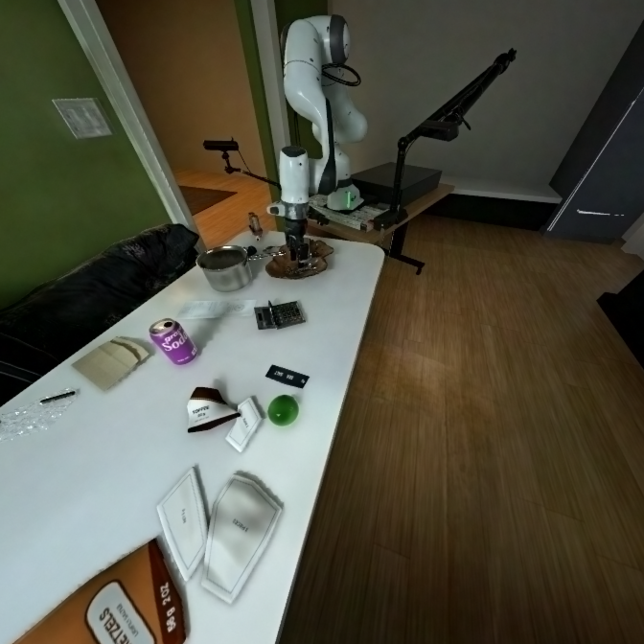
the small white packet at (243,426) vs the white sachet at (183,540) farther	The small white packet
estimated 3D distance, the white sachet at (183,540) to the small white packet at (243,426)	7 inches
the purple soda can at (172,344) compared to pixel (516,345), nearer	The purple soda can at (172,344)
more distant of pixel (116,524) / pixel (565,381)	Pixel (565,381)
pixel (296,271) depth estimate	35 inches
